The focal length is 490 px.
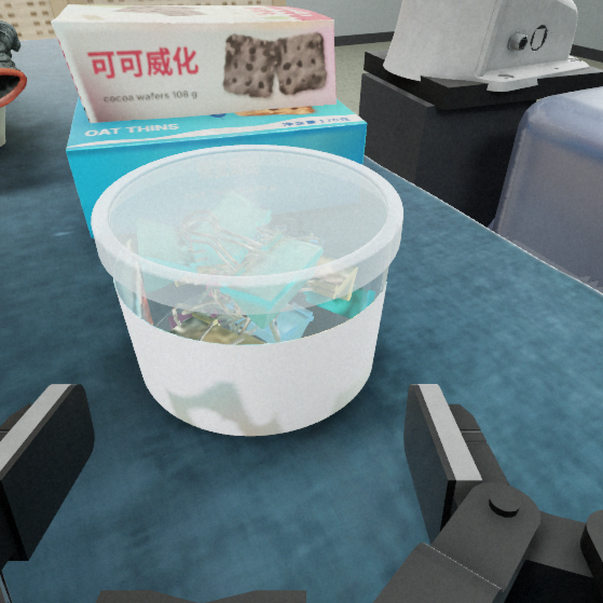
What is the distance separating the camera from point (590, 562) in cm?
7.8

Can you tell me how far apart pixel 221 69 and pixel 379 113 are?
0.336m

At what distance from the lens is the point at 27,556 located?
0.100m

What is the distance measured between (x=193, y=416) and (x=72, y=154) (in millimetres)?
157

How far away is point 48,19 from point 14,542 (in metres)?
1.184

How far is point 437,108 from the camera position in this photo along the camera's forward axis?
493 mm

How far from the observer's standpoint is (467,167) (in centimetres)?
55.1

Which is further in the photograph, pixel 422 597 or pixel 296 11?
pixel 296 11

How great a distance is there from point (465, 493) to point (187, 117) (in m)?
0.259

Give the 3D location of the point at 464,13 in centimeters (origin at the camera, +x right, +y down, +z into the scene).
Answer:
(15.2, -26.9, 46.6)

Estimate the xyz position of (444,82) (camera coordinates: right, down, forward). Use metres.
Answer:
(0.140, -0.212, 0.482)

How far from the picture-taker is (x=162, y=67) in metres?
0.270

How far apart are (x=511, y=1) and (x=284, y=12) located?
27.6cm

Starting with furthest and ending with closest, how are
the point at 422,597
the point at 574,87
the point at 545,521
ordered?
the point at 574,87 → the point at 545,521 → the point at 422,597

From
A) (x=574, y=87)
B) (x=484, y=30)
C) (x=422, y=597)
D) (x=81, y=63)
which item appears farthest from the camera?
(x=574, y=87)

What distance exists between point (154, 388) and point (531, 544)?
129mm

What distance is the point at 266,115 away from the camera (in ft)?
0.946

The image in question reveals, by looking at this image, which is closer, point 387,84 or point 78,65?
point 78,65

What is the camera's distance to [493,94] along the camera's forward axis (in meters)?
0.490

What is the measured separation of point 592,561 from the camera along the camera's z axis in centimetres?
7.7

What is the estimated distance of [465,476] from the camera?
0.305 feet

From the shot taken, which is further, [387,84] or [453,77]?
[387,84]

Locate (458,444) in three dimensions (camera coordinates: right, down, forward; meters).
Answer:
(0.033, 0.030, 0.101)
